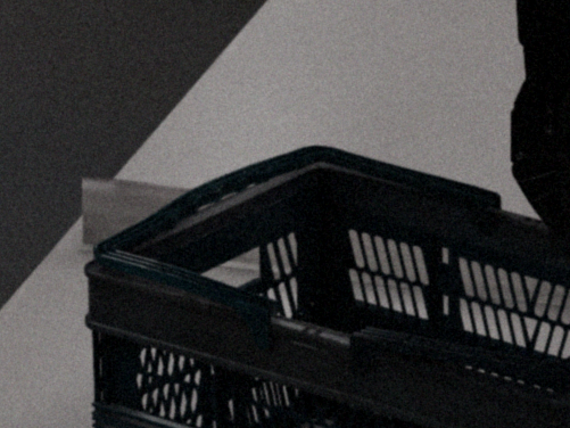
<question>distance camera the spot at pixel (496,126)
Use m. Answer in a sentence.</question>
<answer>By my estimate, the spot at pixel (496,126) is 2.95 m from the camera.</answer>
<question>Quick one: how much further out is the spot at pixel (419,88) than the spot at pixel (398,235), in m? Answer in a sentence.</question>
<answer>Behind the spot at pixel (398,235), at a greater camera distance, sits the spot at pixel (419,88), by 0.59 m.</answer>
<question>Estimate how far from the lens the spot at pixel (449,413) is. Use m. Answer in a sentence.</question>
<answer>Looking through the camera, the spot at pixel (449,413) is about 2.18 m away.</answer>
